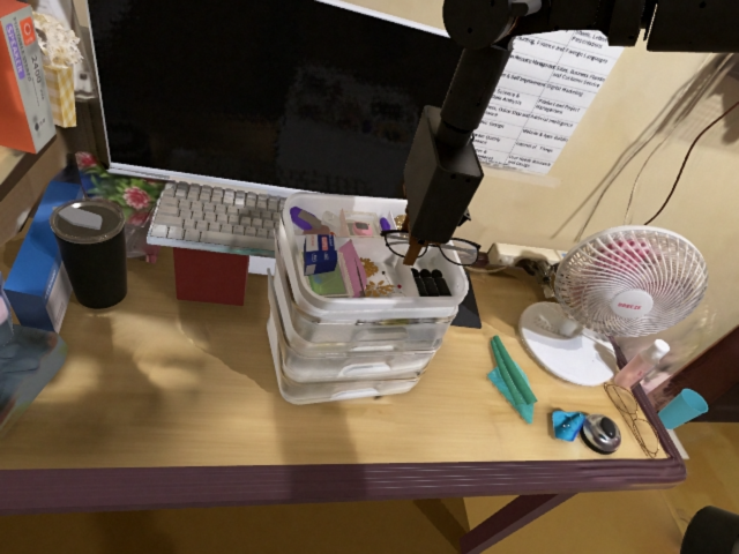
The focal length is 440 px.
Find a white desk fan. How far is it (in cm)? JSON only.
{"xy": [624, 256], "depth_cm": 74.4}
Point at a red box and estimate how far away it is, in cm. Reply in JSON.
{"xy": [199, 264], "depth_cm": 72.4}
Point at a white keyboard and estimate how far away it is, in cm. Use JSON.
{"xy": [193, 208], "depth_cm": 72.2}
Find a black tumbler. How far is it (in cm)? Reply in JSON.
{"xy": [90, 278], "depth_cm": 66.6}
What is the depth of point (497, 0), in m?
0.309
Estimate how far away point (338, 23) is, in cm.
55.9
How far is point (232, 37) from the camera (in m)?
0.559
